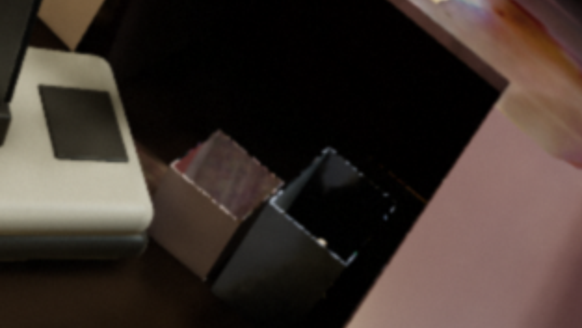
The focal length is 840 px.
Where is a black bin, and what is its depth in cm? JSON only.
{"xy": [313, 207], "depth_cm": 202.7}
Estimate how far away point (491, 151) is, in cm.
140.0
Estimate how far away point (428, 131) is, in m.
2.411
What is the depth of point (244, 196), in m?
2.004
